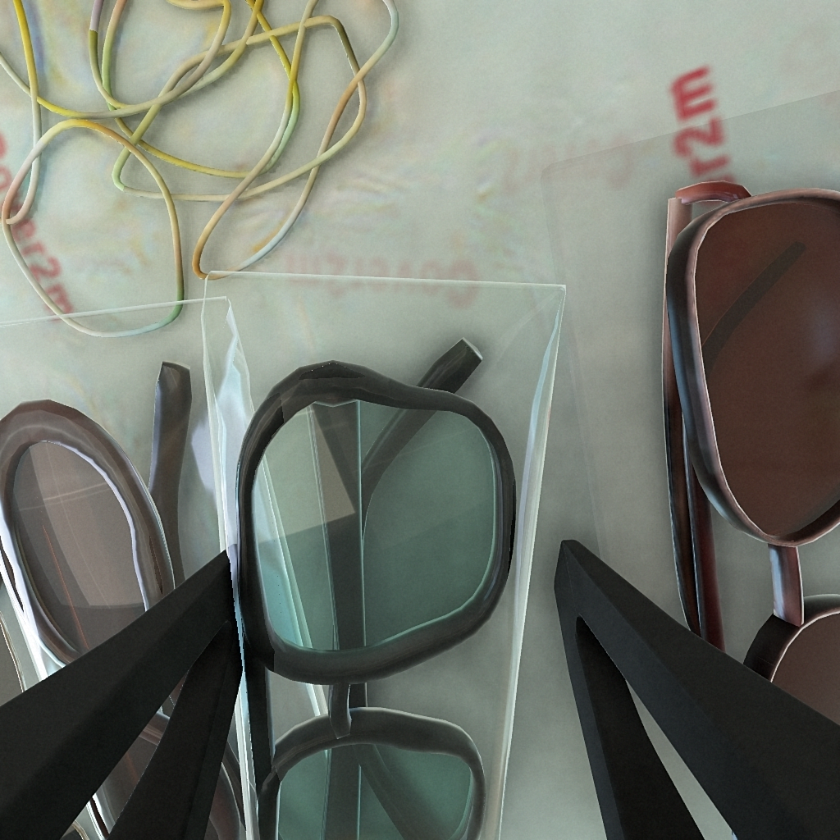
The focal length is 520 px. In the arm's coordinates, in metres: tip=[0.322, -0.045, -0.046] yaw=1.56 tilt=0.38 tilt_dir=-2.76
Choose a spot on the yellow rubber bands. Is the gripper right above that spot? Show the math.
Yellow rubber bands: at (205, 60)
Going straight down, the gripper lands at: (418, 527)
Offset right in the image ≈ -0.045 m
Offset up in the image ≈ 0.107 m
Image right, in the arm's axes = (cos(yaw), sin(yaw)) = (cos(1.56), sin(1.56)) = (0.011, 1.000)
Image up, in the arm's axes = (-sin(yaw), cos(yaw)) = (-1.000, 0.011)
Move = offset right × image right + offset up × image up = -0.045 × (0.011, 1.000) + 0.107 × (-1.000, 0.011) = (-0.107, -0.044) m
New position = tip + move = (0.322, -0.045) + (-0.107, -0.044) = (0.215, -0.089) m
Distance to move = √((-0.107)² + (-0.044)²) = 0.116 m
Lined up (within 0.02 m)? 0.116 ≥ 0.02, so no
